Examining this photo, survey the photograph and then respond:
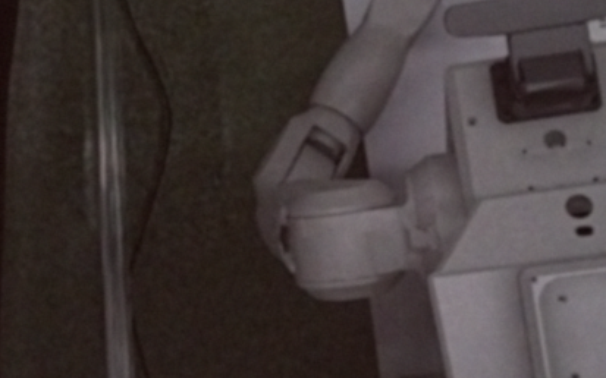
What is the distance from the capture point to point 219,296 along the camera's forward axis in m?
2.382

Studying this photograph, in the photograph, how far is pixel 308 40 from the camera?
2491 mm

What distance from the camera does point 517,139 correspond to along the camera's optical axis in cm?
107.5

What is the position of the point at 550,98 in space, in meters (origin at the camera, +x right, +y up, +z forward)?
(0.225, 0.082, 1.020)

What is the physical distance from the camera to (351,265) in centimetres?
114.2

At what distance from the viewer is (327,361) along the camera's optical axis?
232.1 centimetres

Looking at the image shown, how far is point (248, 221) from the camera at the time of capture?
7.913ft

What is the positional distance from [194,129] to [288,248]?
1.210m

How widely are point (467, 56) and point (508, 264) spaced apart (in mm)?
895

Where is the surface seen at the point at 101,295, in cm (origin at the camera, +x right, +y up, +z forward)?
(-43.8, -23.1, 241.7)

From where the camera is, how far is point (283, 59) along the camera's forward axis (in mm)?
2488

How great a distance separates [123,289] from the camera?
2368 mm

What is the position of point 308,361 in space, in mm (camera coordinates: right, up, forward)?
(11, -356, 2327)

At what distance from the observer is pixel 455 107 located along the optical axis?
43.10 inches
